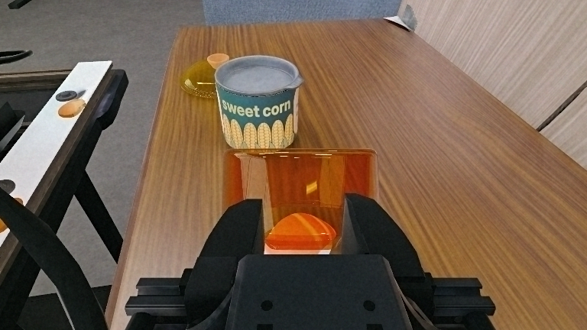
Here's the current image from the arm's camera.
### Estimate the camera's range to the spot at column 9, row 58. Report lengths in millimeters.
The spot at column 9, row 58 sits about 276mm away.

### Who's farther from the camera here, the spot at column 407, row 187 or the spot at column 365, row 210?
The spot at column 407, row 187 is deeper.

### Hey, which is nearer the camera, the spot at column 419, row 4 or the spot at column 475, row 270?
That would be the spot at column 475, row 270.

